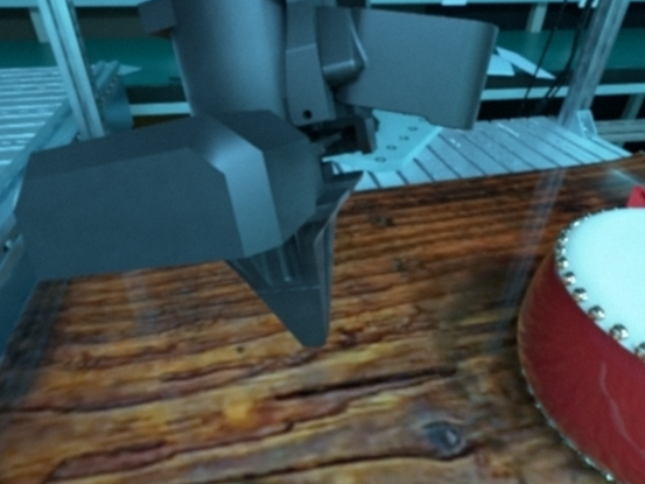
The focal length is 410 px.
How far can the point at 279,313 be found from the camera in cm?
17.8

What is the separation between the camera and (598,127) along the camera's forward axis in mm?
774

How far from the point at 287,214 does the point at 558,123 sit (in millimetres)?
808

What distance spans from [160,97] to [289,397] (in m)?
0.865

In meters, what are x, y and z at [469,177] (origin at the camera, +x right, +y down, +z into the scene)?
(0.203, -0.090, 0.569)

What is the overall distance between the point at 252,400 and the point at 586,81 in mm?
713

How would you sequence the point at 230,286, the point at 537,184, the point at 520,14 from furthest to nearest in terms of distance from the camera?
the point at 520,14, the point at 537,184, the point at 230,286

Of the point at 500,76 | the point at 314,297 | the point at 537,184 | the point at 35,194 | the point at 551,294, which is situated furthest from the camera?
the point at 500,76

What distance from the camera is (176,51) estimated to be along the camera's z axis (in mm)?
143

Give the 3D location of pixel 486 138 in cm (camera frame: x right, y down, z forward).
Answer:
(27.7, -17.6, 68.8)

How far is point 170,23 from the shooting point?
5.34 inches

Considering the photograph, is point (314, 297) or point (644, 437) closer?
point (314, 297)

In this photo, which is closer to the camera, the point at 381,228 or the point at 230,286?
the point at 230,286

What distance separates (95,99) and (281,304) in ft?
1.624

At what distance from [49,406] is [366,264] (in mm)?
280

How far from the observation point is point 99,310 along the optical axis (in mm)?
365

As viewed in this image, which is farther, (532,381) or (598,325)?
(532,381)

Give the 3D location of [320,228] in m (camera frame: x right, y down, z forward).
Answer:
(-0.001, -0.005, 0.146)

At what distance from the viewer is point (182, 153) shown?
0.074 m

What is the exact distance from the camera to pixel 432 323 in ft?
1.180

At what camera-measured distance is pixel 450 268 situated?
1.366 ft

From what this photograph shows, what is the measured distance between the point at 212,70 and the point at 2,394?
299 mm

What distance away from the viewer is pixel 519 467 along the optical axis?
26.8 centimetres
